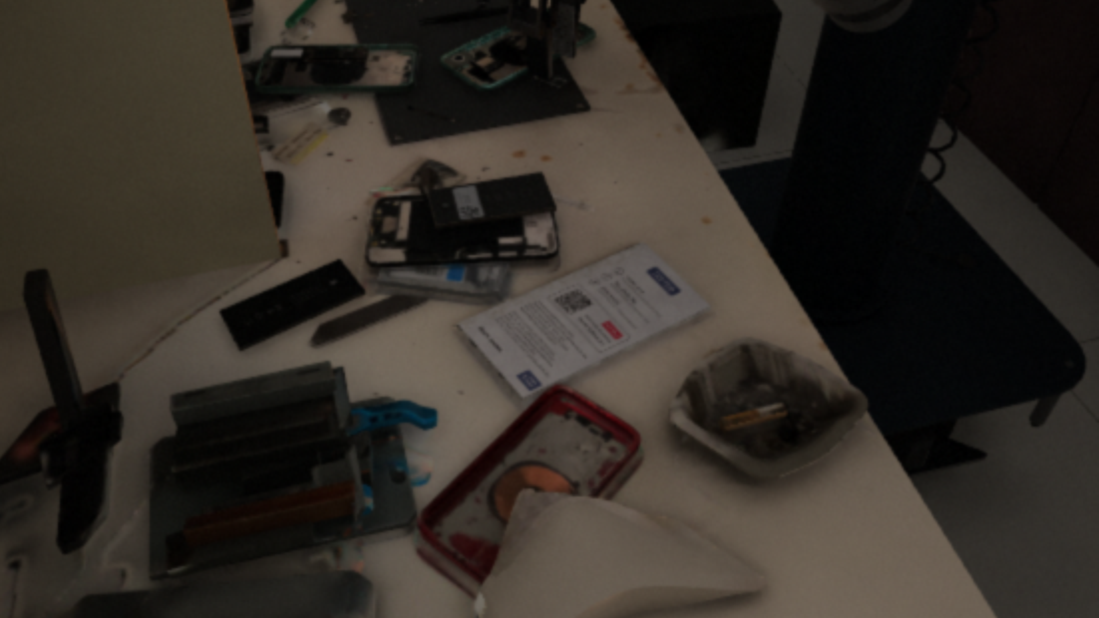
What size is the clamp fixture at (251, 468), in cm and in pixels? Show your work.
True size ≈ 16.4 cm
Endpoints: (149, 491), (402, 436)
Size in pixels = √((402 − 149)² + (491 − 436)²) = 259 px
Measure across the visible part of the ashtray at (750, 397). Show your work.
True size ≈ 10.0 cm
Endpoints: (698, 364), (832, 450)
Size in pixels = √((832 − 698)² + (450 − 364)²) = 159 px
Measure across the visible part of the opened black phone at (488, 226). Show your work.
True size ≈ 15.1 cm
Endpoints: (367, 232), (556, 223)
Size in pixels = √((556 − 367)² + (232 − 223)²) = 189 px
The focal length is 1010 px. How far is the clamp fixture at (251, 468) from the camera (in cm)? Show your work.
Distance from the camera = focal length × true size ÷ size in pixels = 1010 × 16.4 ÷ 259 = 64.0 cm
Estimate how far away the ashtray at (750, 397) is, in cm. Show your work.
Distance from the camera = focal length × true size ÷ size in pixels = 1010 × 10.0 ÷ 159 = 63.5 cm
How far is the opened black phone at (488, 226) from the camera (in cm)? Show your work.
Distance from the camera = focal length × true size ÷ size in pixels = 1010 × 15.1 ÷ 189 = 80.7 cm
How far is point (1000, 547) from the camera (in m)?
1.393
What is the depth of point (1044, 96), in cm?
182.0
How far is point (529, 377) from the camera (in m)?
0.696
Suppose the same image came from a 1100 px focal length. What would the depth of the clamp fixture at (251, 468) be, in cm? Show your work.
Distance from the camera = focal length × true size ÷ size in pixels = 1100 × 16.4 ÷ 259 = 69.7 cm
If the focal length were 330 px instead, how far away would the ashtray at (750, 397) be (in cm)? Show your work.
Distance from the camera = focal length × true size ÷ size in pixels = 330 × 10.0 ÷ 159 = 20.8 cm
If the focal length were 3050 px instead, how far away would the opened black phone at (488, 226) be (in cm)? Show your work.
Distance from the camera = focal length × true size ÷ size in pixels = 3050 × 15.1 ÷ 189 = 243.7 cm
